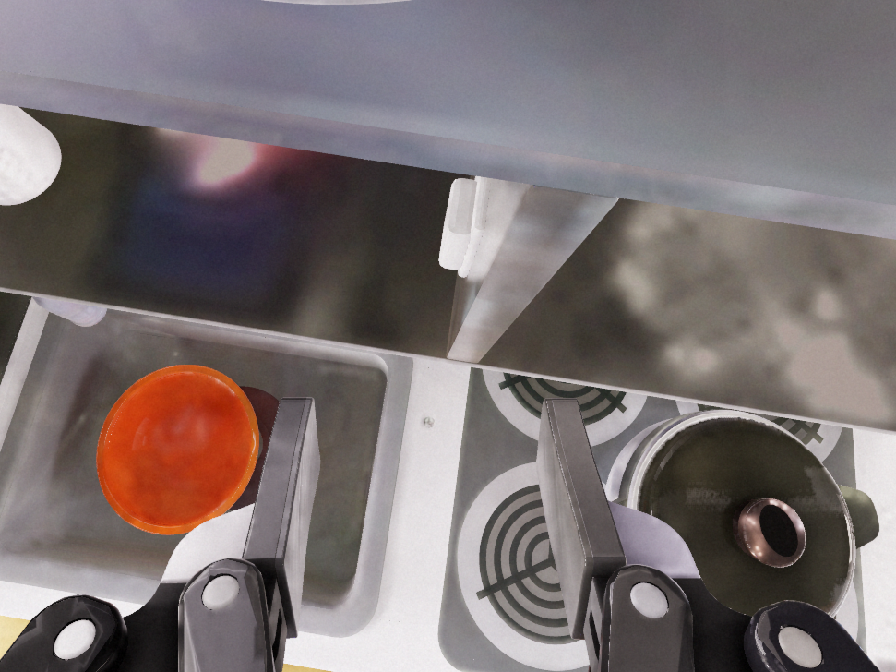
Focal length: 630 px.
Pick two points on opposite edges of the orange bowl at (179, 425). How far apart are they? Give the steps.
Actual size ≈ 11.0 cm
Edges: (101, 487), (253, 409)
Apparent size = √((253 − 101)² + (487 − 409)²) = 171 px
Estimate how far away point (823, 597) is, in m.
0.322
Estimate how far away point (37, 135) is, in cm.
22.8
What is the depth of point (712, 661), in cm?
8.8
